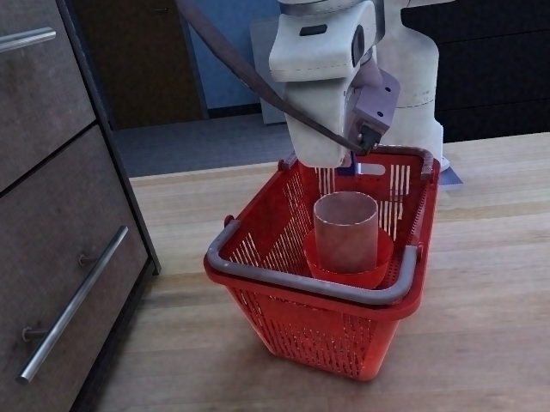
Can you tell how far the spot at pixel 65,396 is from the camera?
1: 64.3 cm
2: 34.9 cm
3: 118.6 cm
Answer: 2
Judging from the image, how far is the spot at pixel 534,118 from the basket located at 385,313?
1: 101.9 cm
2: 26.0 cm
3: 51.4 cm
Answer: 1
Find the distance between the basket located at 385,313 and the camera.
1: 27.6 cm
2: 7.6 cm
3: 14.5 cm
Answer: 1
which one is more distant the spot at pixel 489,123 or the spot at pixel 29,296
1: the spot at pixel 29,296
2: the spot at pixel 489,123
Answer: 2
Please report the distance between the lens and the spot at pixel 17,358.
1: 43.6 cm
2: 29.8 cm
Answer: 2
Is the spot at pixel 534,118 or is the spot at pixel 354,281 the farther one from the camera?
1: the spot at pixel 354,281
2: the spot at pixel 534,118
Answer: 2
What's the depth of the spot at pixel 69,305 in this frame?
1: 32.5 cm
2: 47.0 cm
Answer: 1
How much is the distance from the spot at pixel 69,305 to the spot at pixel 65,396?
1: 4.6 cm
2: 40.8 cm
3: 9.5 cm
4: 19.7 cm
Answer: 3
